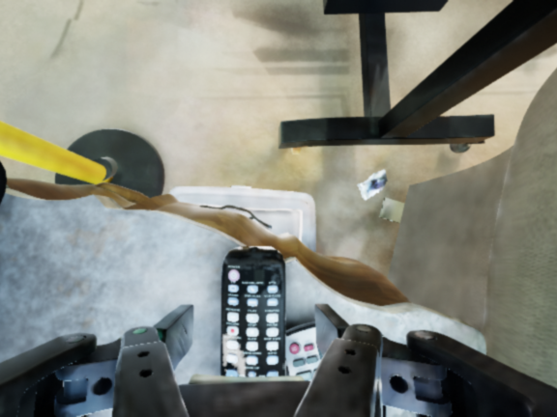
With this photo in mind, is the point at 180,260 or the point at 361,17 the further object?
the point at 361,17

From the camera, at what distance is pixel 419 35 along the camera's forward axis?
872 mm

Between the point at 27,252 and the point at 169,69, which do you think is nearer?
the point at 27,252

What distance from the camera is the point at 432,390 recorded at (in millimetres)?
75

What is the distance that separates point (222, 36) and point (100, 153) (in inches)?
23.57

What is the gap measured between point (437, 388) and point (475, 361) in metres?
0.019

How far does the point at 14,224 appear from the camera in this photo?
172 millimetres

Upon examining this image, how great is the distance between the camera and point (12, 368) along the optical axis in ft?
0.174

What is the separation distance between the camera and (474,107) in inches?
34.02

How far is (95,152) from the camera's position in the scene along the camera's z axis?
0.681 m

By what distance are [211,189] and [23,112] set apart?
0.777 m

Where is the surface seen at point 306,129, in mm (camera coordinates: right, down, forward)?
(72, -227, 657)

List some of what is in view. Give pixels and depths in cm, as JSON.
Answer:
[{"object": "black remote control", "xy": [251, 327], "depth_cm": 15.7}, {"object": "wrapper", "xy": [379, 178], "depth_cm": 78.7}]

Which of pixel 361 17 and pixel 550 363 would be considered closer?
pixel 550 363

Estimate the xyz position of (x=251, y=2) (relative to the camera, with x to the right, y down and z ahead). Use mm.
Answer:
(-107, -763, 825)

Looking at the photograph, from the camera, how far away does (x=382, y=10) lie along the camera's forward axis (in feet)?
2.337

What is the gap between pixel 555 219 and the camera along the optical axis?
188 millimetres

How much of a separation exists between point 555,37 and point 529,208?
1.022ft
